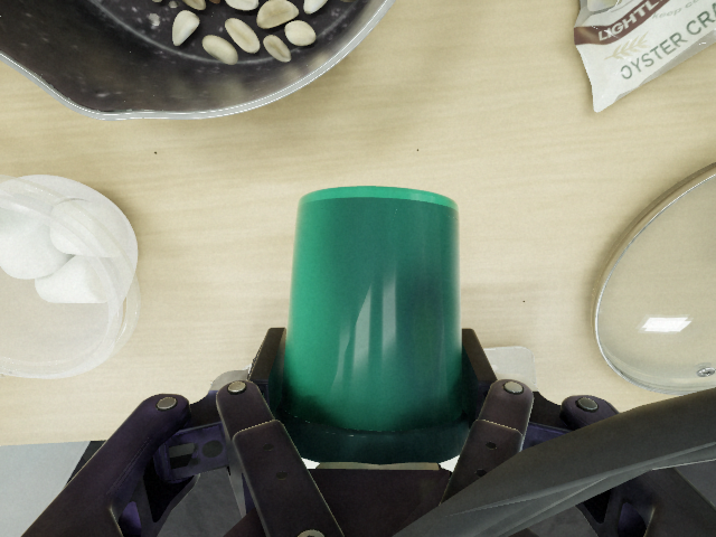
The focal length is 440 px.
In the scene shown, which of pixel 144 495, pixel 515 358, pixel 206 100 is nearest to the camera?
pixel 144 495

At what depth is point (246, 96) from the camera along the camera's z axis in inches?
5.84

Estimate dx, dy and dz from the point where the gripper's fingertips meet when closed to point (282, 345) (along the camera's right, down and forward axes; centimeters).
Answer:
(-3.3, -0.2, -1.7)

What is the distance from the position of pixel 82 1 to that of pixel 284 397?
7.11 inches

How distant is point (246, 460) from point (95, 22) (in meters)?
0.19

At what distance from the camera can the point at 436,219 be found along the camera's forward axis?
0.14 metres

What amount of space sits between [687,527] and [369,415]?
74 mm

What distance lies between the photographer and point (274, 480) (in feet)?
0.30

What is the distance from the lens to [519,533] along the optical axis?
87mm

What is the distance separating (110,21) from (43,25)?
40 millimetres

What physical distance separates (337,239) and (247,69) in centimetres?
10.9

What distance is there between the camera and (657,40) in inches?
7.19

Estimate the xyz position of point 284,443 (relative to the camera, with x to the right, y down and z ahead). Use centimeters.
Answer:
(-1.7, 4.0, 10.1)

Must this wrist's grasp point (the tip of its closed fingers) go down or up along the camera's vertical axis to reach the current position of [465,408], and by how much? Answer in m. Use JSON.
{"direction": "down", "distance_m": 0.018}

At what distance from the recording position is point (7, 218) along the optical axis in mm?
205

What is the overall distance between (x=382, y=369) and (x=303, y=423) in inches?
1.15

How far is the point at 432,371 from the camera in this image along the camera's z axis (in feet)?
0.44

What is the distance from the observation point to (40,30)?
0.15 m

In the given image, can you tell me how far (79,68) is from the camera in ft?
0.48

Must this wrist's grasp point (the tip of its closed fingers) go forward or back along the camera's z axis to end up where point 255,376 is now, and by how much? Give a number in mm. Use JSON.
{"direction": "back", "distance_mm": 42}

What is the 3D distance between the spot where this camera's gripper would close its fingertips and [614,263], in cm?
15.3

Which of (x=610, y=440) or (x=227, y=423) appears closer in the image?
(x=610, y=440)

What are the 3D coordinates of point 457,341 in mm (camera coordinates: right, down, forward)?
(33, 24, 145)

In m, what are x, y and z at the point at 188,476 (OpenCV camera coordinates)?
(-0.047, 0.058, 0.123)

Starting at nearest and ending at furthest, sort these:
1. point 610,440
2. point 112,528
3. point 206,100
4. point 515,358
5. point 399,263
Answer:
point 610,440
point 112,528
point 399,263
point 206,100
point 515,358

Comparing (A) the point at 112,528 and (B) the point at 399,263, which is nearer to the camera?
(A) the point at 112,528

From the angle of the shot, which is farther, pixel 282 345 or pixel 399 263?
pixel 282 345
